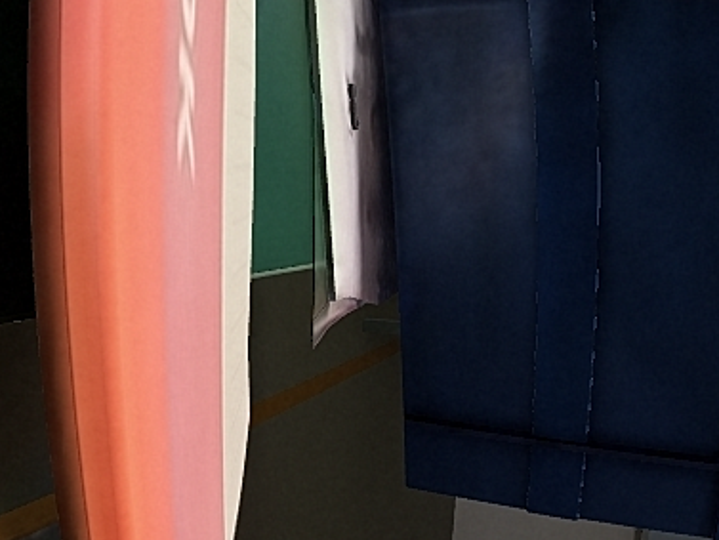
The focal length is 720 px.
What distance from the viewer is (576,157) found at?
318mm

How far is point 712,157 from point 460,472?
0.22 m

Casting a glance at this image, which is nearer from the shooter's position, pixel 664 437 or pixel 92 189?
pixel 92 189

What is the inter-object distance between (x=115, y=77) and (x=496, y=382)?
343 mm

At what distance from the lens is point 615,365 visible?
339 mm

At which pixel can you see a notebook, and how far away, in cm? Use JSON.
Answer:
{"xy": [136, 346], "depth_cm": 5.3}

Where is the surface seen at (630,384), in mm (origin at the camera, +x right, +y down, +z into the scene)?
(136, 55, 338)

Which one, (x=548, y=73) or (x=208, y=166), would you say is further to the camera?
(x=548, y=73)

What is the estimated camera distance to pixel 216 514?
0.10 meters

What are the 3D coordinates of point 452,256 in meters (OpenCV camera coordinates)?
(0.047, -0.007, 0.362)

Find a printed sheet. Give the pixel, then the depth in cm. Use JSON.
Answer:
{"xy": [338, 10], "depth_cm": 28.9}

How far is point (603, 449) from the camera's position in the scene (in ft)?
1.14

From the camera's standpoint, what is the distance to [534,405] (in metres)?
0.36

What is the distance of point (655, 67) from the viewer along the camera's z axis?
293mm

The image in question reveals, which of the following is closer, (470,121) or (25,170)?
(25,170)

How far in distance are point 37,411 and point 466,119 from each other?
96.2cm

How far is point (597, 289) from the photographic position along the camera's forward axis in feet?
1.09

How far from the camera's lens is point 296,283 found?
1.89 m

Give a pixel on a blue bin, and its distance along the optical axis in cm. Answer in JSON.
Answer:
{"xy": [519, 10], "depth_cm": 31.2}

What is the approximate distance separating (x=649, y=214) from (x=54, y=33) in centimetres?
31.0
